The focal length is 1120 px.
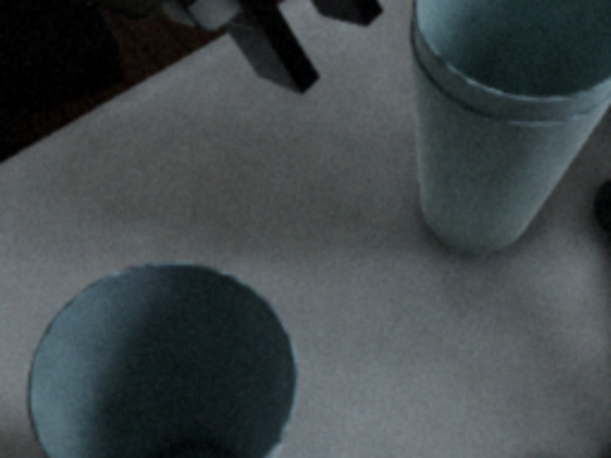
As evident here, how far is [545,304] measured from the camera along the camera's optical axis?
527 mm

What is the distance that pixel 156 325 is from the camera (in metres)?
0.41

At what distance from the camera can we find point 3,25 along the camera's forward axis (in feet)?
4.86

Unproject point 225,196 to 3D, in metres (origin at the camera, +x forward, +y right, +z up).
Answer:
(0.556, -0.040, 0.016)

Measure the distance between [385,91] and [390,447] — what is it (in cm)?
19.5

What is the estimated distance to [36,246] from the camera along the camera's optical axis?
1.772ft

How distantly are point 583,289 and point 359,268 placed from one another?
107 mm

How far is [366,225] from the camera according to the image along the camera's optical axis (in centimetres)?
54.8

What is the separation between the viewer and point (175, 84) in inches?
23.28

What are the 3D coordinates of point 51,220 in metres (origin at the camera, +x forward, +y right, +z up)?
(0.548, -0.124, 0.004)

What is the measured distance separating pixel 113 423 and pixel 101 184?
0.16m

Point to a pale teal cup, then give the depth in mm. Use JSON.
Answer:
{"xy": [528, 17], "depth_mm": 484}

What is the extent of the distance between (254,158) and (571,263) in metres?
0.17

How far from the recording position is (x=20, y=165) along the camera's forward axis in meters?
0.56

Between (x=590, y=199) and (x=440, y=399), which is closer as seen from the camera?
(x=440, y=399)

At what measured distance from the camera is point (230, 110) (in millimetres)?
583
